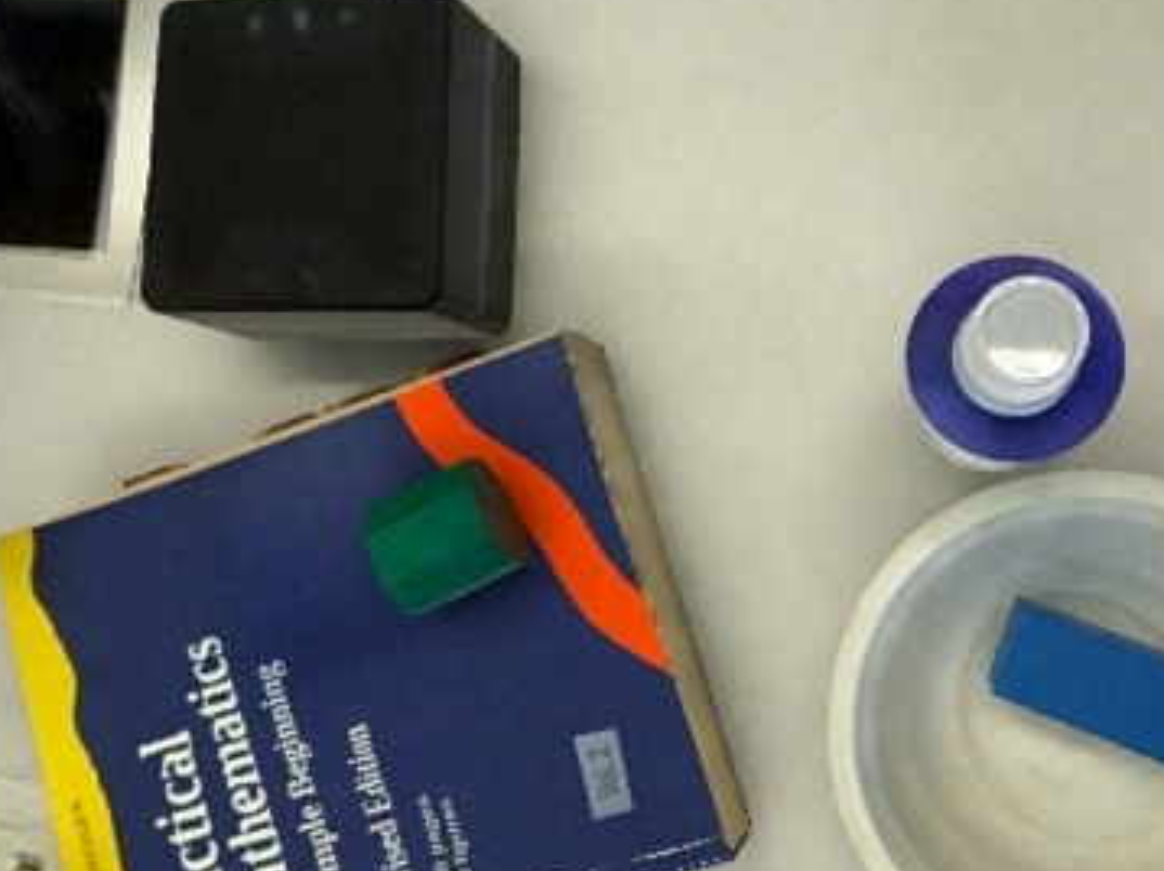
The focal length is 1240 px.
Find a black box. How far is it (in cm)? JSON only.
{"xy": [323, 173], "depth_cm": 43.5}
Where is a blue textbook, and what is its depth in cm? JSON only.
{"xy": [346, 716], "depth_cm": 43.4}
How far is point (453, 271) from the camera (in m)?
0.429
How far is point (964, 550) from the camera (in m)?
0.396
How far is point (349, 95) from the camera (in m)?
0.435
